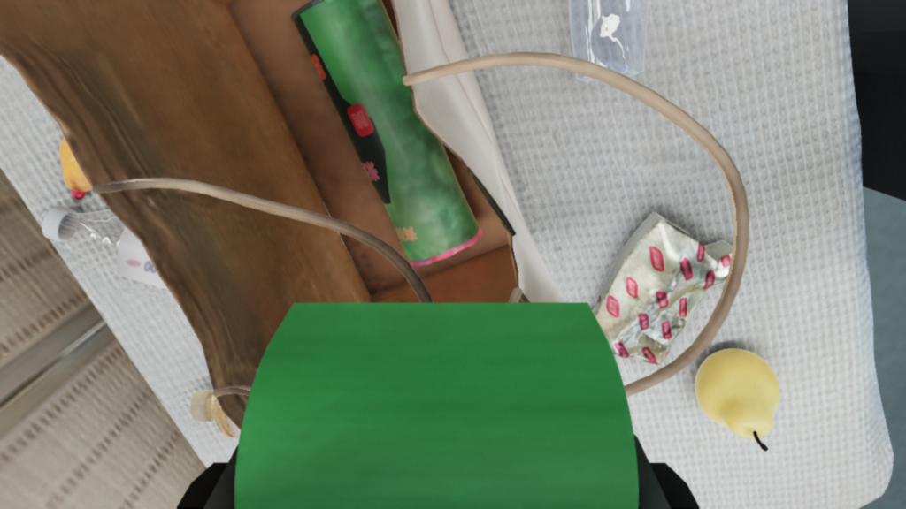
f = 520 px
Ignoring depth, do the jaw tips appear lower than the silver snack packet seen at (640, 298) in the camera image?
Yes.
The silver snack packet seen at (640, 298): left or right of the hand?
Right.
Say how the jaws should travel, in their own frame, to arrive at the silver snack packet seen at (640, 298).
17.4cm to the right / 13.6cm down / 34.4cm forward.
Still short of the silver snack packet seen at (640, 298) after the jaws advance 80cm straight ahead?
No.
